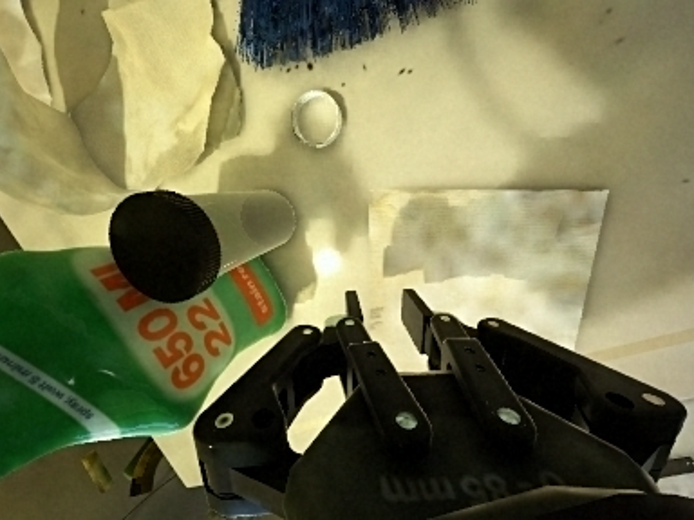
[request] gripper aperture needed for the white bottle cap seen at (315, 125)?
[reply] about 3.5 centimetres
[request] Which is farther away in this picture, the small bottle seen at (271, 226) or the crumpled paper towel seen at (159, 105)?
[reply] the crumpled paper towel
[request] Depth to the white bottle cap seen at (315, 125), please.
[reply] about 19.0 centimetres
